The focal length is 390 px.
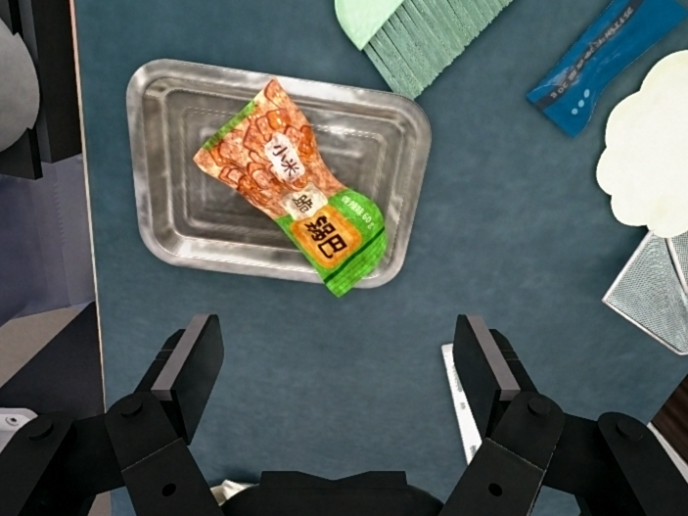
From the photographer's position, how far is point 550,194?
372mm

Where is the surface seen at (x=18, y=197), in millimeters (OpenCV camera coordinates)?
(-434, -81, 513)

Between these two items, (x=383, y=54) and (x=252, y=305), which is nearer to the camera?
(x=383, y=54)

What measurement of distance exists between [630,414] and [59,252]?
0.84m

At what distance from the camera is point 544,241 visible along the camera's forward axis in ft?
1.29

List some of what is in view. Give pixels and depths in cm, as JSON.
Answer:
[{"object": "blue snack packet", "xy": [640, 25], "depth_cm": 29.6}]

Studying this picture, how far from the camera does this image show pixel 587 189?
0.37m

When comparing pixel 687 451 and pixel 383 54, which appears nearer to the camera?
pixel 383 54

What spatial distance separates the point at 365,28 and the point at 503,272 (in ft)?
0.89

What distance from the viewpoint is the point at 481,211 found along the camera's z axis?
380 mm

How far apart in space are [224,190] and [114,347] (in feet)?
0.81

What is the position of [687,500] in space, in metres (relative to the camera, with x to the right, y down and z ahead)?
(0.068, 0.048, 0.077)

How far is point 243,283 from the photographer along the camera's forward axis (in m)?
0.42

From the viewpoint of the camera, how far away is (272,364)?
0.47 metres

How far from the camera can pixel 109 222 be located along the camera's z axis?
38.7 cm

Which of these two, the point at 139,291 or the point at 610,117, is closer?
the point at 610,117

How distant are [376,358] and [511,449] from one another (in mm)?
387

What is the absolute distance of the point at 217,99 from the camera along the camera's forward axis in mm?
332
